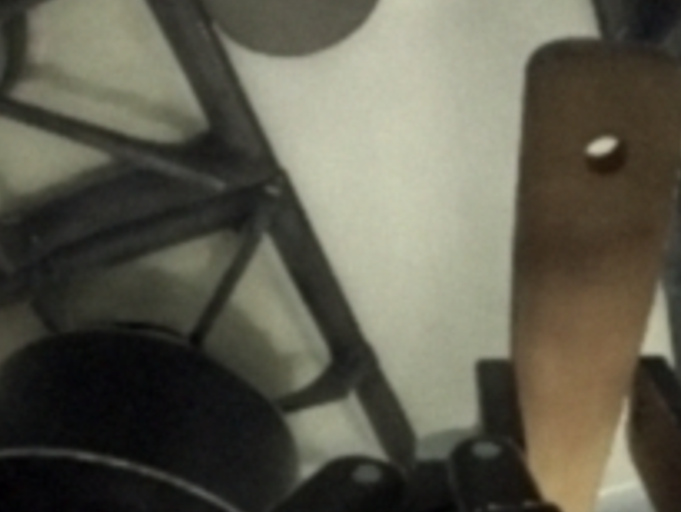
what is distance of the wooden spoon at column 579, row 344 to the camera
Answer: Close to 0.148 meters.
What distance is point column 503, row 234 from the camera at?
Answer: The camera is 0.358 meters from point column 503, row 234.
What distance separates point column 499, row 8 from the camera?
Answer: Point column 499, row 8 sits about 0.296 meters away.
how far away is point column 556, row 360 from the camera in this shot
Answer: Approximately 0.151 meters.
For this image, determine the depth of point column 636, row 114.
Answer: Depth: 0.121 meters.
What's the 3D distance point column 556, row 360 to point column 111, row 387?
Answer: Close to 0.223 meters.
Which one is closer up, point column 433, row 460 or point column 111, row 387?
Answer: Pretty sure it's point column 433, row 460.
